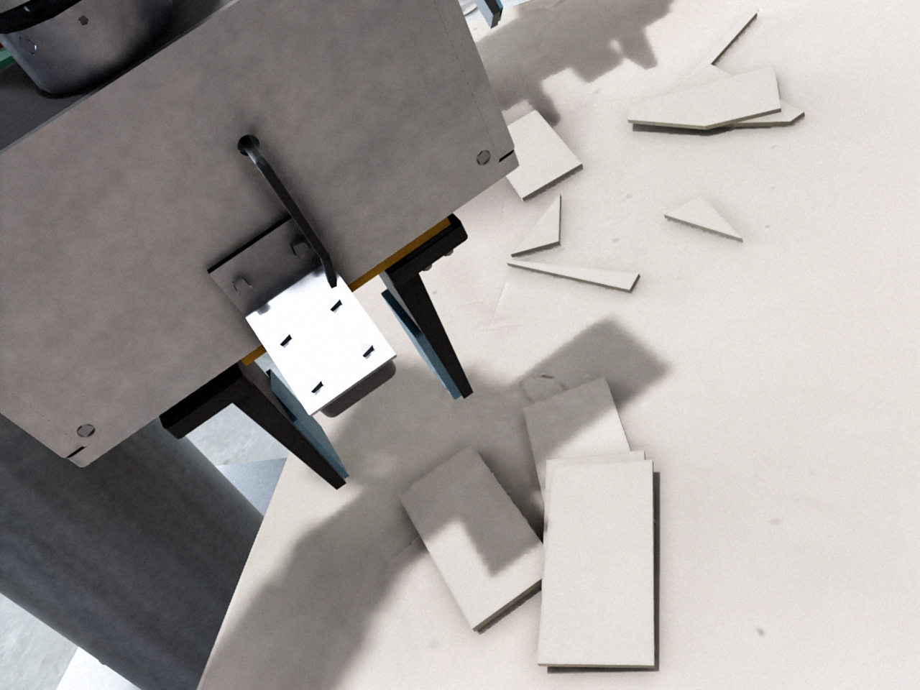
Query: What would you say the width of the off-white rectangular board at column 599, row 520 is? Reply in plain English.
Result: A grasp on the off-white rectangular board at column 599, row 520 requires a jaw opening of about 0.036 meters.
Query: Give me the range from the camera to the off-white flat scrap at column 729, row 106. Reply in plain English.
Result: The distance between the lens and the off-white flat scrap at column 729, row 106 is 0.416 meters.
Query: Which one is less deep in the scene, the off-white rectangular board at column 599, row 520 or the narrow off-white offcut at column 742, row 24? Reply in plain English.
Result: Of the two, the off-white rectangular board at column 599, row 520 and the narrow off-white offcut at column 742, row 24, the one nearest the camera is the off-white rectangular board.
